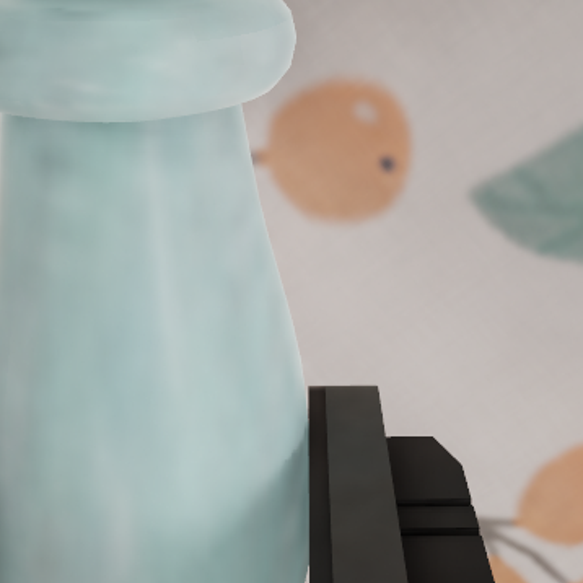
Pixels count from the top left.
what is distance of the toy hammer @ (101, 403) to the camera
Write numbers in words. seventy-one millimetres
Work out how far the spot at (360, 324) is from the camera's viewpoint. Write numbers in words. one hundred sixty-two millimetres
What's the distance from my viewpoint to the spot at (121, 135)? Write numbers in words. sixty-seven millimetres
Depth to the spot at (559, 362), please. Write numbers in words. one hundred sixty-four millimetres
